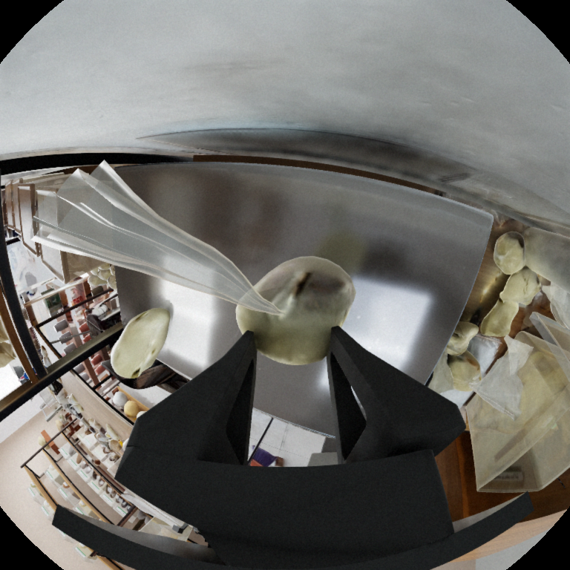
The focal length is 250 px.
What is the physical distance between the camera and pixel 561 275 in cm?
15.4

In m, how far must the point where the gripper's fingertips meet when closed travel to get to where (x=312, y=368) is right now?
0.106

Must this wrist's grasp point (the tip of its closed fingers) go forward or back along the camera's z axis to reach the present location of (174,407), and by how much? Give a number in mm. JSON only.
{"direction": "back", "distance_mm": 67}

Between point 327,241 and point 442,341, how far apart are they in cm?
11.8

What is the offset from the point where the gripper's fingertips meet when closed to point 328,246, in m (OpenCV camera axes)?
(0.028, -0.052, 0.052)

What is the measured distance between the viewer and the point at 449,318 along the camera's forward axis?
0.156 meters

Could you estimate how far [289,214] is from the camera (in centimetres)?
17.5

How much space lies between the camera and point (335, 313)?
0.107 m

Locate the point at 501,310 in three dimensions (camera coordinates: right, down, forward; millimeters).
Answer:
(306, 36, 257)

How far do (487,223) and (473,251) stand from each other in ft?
0.075

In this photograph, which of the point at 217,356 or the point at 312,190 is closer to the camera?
the point at 312,190

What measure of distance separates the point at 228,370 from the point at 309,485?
0.045 meters

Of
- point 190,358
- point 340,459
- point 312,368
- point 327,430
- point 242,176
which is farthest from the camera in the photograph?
point 190,358

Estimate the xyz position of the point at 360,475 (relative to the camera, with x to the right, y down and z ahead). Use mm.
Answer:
(15, 37, 37)

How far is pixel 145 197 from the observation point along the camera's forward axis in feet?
0.717

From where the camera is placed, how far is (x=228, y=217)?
7.58 inches

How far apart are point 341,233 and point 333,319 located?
0.080 m

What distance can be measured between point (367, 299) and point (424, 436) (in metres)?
0.139

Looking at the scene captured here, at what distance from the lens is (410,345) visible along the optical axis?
17.3 cm

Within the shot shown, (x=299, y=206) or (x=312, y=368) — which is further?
(x=312, y=368)

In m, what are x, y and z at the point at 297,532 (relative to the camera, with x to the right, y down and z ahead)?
(0.002, 0.045, 0.029)

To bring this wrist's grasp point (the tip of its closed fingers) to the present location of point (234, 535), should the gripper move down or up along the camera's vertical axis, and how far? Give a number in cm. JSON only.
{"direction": "down", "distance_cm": 2.2}

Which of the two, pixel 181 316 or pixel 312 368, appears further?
pixel 181 316

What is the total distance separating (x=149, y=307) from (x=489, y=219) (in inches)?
13.42

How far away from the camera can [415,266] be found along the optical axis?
0.507ft

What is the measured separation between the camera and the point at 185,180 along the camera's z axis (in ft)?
0.642

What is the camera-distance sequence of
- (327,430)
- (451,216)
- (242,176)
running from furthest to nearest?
(327,430) > (242,176) > (451,216)
